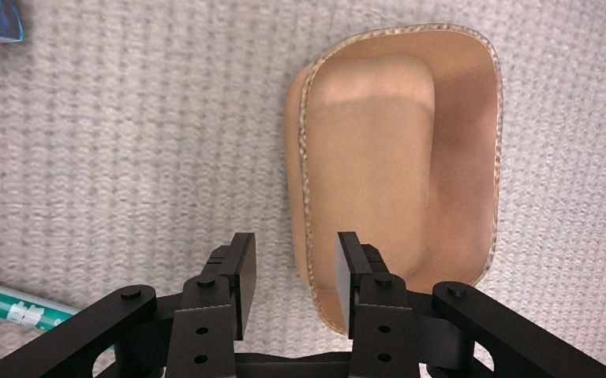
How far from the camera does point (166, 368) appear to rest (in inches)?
2.94

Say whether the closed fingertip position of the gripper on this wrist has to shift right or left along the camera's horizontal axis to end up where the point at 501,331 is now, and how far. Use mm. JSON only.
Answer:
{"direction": "right", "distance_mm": 46}

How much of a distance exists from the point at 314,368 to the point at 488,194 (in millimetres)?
201

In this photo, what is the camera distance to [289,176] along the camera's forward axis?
0.261 metres

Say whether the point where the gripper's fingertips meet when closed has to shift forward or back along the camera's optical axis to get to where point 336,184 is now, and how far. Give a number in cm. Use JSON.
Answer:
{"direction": "forward", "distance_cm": 11.9}

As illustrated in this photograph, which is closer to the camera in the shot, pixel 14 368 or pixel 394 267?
pixel 14 368

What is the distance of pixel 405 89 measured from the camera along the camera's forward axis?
10.69 inches

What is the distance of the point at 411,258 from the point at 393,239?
0.074 feet

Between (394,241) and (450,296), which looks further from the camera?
(394,241)

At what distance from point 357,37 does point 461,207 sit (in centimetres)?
13.0

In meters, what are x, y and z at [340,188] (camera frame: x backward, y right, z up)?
(-0.276, 0.024, 0.000)

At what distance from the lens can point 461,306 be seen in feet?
0.338

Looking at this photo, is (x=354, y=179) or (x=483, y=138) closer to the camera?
(x=483, y=138)

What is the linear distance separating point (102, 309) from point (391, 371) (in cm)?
7.0

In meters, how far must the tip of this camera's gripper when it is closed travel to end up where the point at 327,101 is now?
0.133

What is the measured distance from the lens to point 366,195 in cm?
28.2

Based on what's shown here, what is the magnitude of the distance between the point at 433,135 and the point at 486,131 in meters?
0.044

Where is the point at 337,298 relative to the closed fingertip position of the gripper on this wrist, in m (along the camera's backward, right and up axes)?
(-0.124, 0.025, -0.045)

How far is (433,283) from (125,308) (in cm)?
22.1

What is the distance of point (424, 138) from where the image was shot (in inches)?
11.16

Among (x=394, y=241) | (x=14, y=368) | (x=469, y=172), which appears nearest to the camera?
(x=14, y=368)

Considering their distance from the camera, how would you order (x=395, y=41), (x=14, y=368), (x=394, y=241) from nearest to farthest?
(x=14, y=368) → (x=395, y=41) → (x=394, y=241)

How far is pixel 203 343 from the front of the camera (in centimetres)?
8.1

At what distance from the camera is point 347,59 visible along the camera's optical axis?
0.257 m

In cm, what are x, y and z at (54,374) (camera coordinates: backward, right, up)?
(-8.3, -4.9, -3.6)

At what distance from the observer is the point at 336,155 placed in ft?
0.885

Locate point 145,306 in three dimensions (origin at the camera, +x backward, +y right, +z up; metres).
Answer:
(-0.106, -0.039, -0.029)
